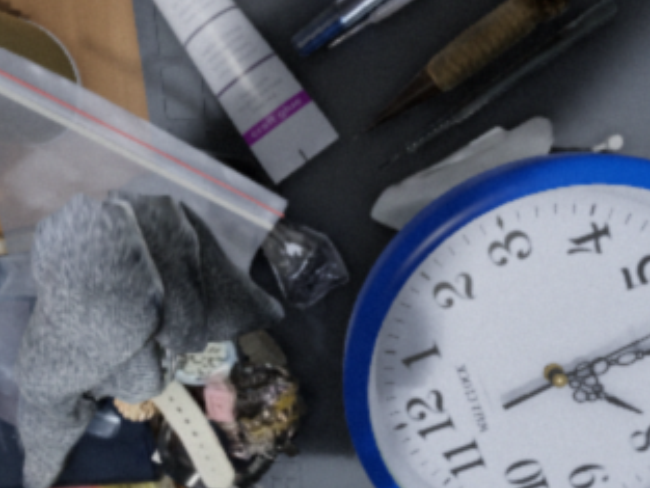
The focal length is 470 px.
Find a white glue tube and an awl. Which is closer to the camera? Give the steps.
White glue tube: pixel (287, 136), depth: about 25.6 cm
Awl: pixel (549, 1), depth: about 23.0 cm
Comparison: 23.0 < 25.6
Answer: awl
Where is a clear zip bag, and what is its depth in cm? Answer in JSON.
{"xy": [59, 154], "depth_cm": 20.0}
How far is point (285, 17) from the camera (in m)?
0.250
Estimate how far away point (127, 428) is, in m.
0.277
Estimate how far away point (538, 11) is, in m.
0.232
